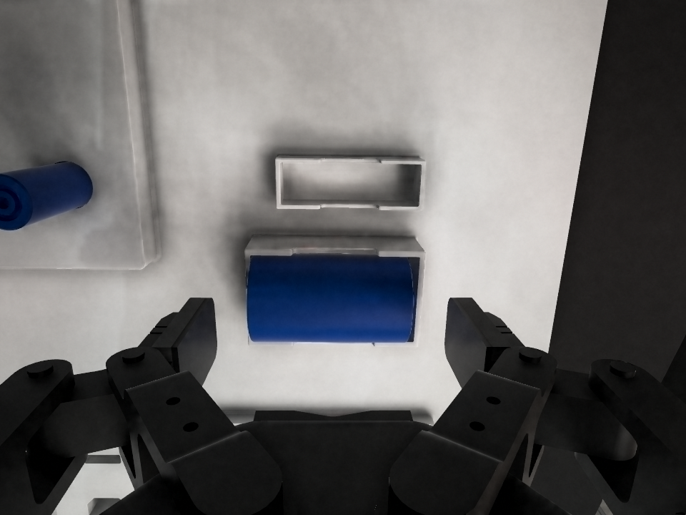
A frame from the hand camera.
| the surface at (445, 50) → the surface at (577, 261) length (millimetres) | 105 |
| range to the surface at (423, 425) (millimetres) | 87 |
| Euclidean distance the surface at (663, 452) to the surface at (531, 410) (millimetres) | 23 |
| distance between the surface at (354, 428) and the surface at (423, 425) (millimetres) | 13 |
| the surface at (531, 410) observed depth (millimetres) | 84 |
| the surface at (445, 50) z distance from camera (millimetres) | 166 |
